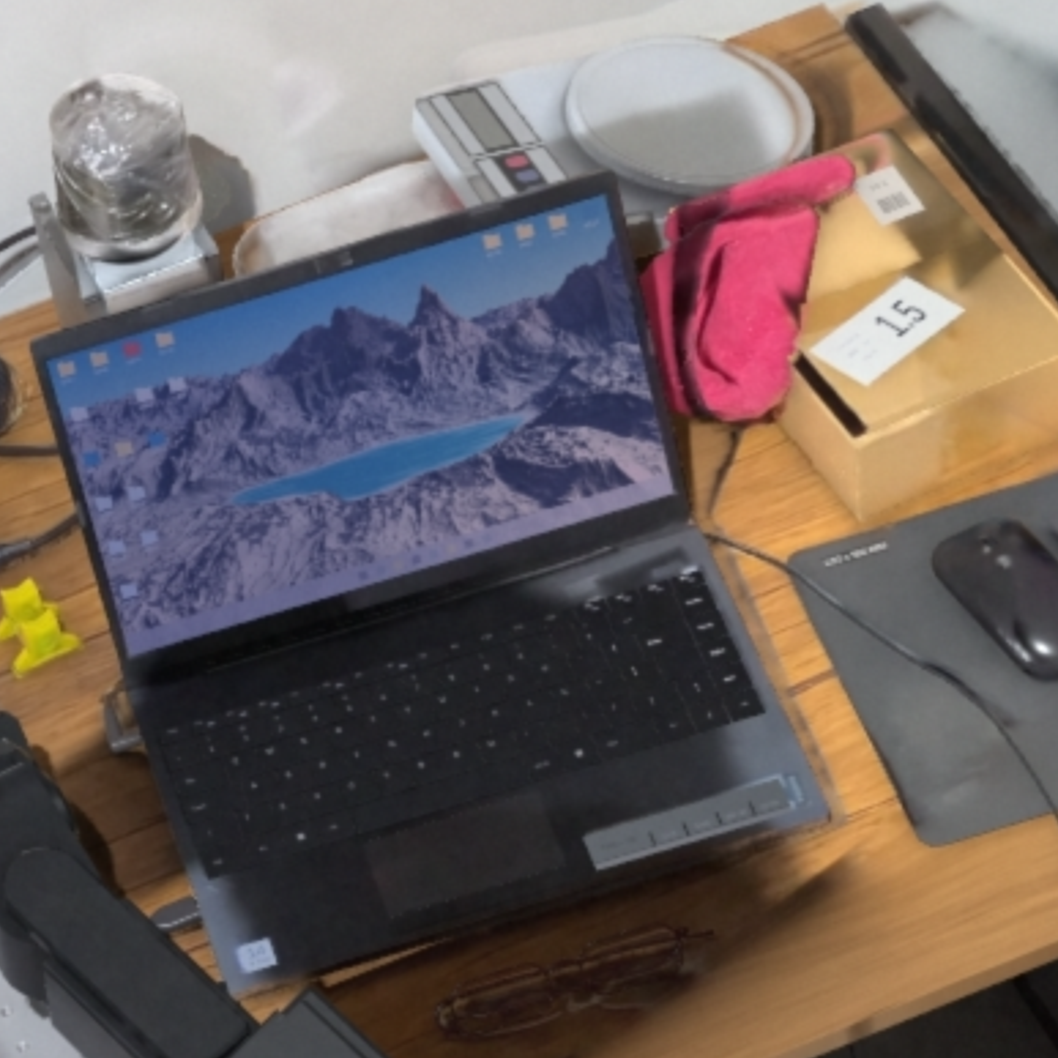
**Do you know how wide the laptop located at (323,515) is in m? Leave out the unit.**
0.3

